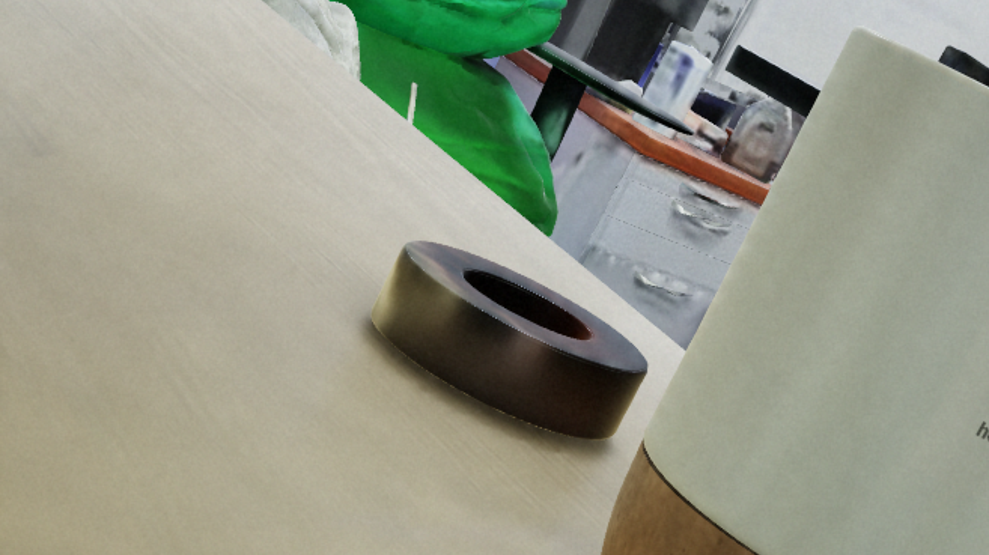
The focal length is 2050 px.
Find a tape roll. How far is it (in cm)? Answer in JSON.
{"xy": [437, 325], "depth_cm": 46.4}
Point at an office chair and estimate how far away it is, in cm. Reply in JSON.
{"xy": [602, 87], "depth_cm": 238.2}
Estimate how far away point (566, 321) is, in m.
0.51
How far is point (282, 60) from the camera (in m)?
0.81
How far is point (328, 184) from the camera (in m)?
0.62
